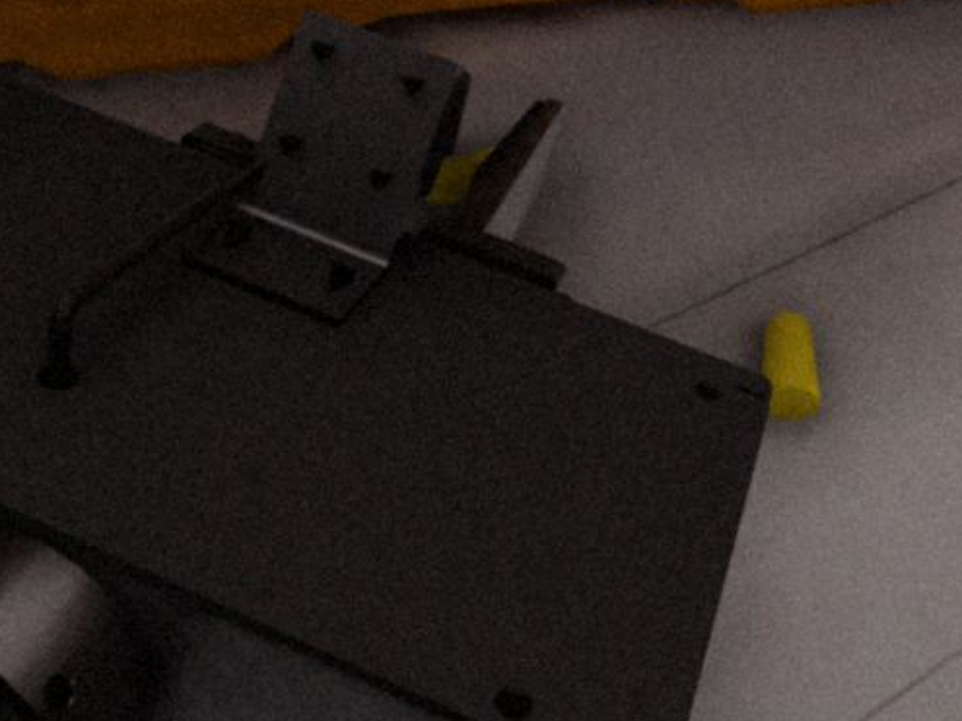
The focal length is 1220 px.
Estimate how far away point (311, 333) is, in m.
0.18
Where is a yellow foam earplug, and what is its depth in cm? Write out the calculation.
Pixel: (799, 368)
Edges: (781, 313), (795, 419)
Size in pixels = sqrt((795 - 781)**2 + (419 - 313)**2) = 107 px
Actual size ~ 2.4 cm
Depth = focal length * actual size / size in pixels = 1220 * 2.4 / 107 = 27.4 cm
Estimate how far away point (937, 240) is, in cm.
30.9
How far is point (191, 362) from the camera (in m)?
0.17
